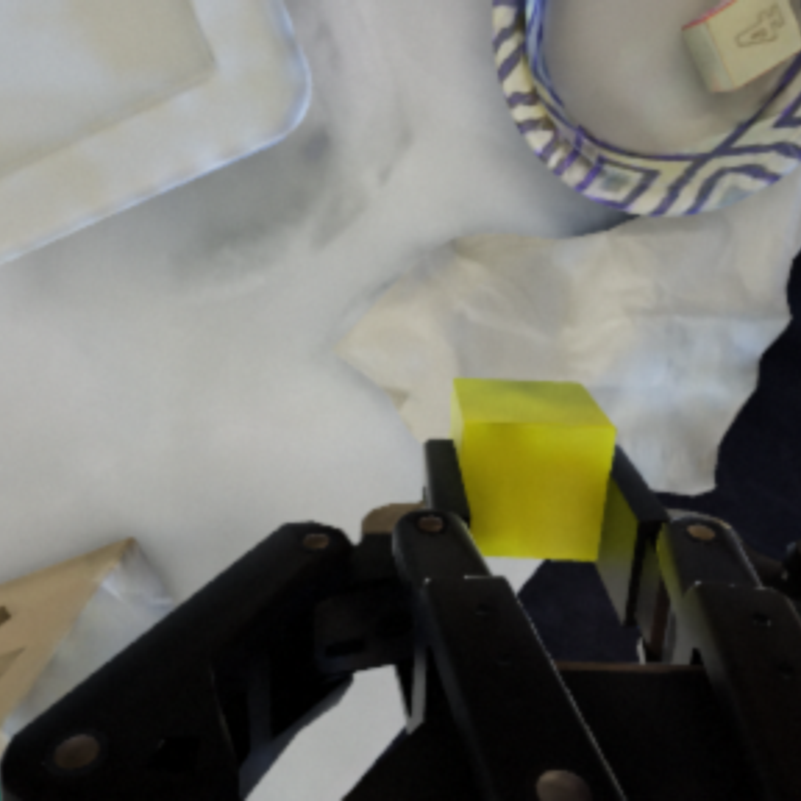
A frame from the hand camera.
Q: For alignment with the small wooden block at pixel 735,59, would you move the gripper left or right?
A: right
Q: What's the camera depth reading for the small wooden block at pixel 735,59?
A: approx. 30.0 cm
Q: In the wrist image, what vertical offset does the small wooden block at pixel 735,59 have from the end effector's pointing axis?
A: 9.9 cm up
